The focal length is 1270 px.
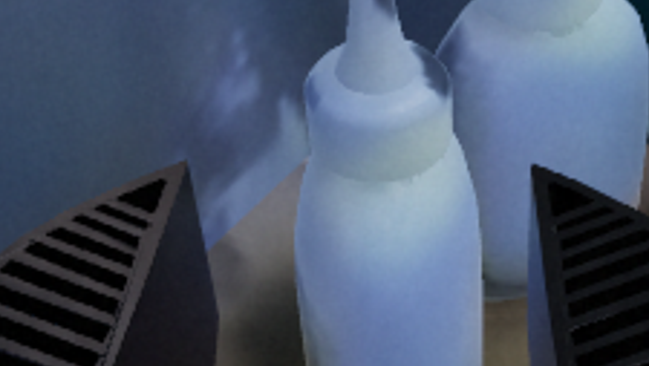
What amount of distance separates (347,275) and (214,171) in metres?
0.08

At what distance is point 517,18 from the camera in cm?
20.7

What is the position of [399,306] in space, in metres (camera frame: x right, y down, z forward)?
(0.011, 0.018, 0.186)

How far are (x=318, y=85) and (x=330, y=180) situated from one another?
1.5 cm

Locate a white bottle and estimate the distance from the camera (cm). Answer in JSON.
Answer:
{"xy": [390, 332], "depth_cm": 18.8}

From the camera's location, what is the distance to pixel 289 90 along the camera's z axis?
0.879ft

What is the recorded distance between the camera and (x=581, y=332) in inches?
4.43

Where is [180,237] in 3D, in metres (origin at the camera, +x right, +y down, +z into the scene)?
(-0.014, 0.006, 0.132)

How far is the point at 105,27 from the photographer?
0.706 feet

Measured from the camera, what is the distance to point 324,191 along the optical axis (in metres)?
0.19

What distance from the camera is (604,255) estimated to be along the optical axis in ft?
0.40

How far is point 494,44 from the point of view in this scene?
21.0cm

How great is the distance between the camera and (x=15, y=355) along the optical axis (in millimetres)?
115
